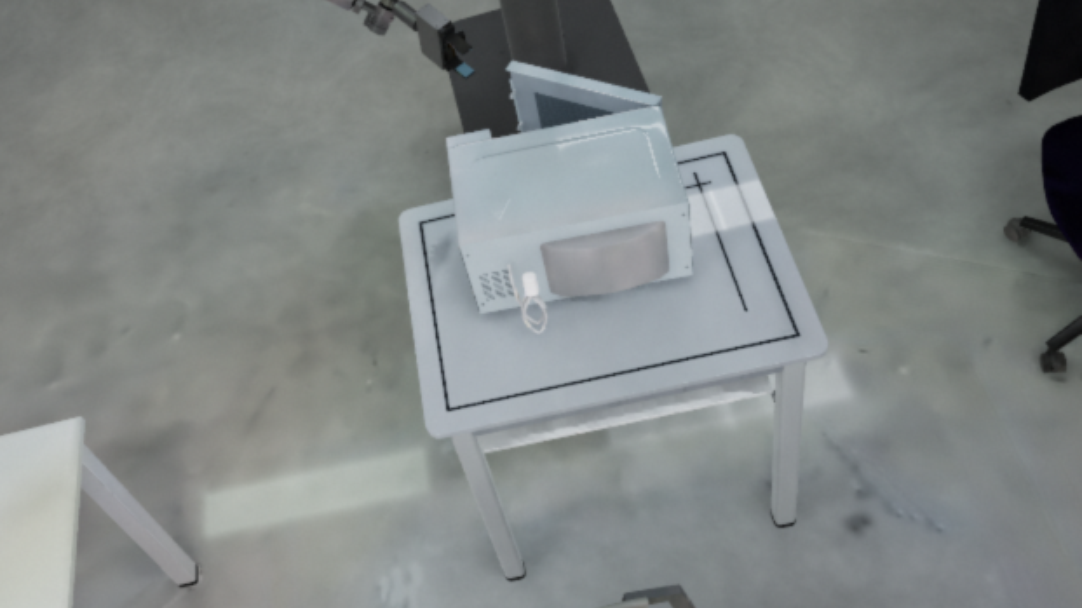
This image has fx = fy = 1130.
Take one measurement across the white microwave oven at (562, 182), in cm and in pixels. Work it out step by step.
Real size ≈ 52.6 cm
Opposite edges: (532, 64), (591, 294)
Apparent size = √((591 - 532)² + (294 - 64)²) = 237 px
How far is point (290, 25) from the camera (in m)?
4.419
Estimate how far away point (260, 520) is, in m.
3.080
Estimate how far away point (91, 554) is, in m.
3.129
